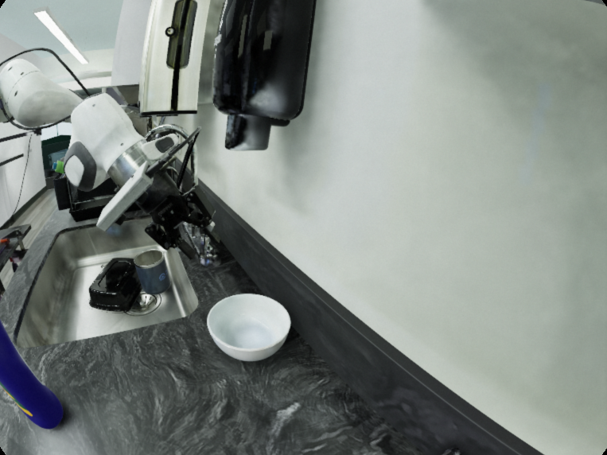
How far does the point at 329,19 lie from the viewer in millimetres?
247

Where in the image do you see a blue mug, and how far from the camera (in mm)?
(153, 274), 597 mm

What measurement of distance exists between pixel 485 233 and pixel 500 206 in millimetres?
24

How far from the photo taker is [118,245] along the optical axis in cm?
73.9

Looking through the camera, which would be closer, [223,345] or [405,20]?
[405,20]

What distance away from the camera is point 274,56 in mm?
236

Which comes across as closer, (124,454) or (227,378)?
(124,454)

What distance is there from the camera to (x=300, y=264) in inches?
15.15

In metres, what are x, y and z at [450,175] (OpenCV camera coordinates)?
(0.118, -0.042, 0.182)

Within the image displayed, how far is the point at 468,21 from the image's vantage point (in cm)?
13.0

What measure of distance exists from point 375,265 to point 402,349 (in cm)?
9.9

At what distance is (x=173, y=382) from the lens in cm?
27.1

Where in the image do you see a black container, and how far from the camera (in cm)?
[110, 285], 55.0 cm

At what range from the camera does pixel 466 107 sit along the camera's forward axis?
157mm

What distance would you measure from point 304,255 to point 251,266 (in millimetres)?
173

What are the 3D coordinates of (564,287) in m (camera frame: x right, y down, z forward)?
(0.183, 0.042, 0.111)

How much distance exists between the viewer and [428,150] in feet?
0.637

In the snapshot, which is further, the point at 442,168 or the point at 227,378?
the point at 227,378

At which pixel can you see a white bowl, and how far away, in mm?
[268, 323], 389 mm

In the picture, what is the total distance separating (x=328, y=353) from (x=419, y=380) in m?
0.151
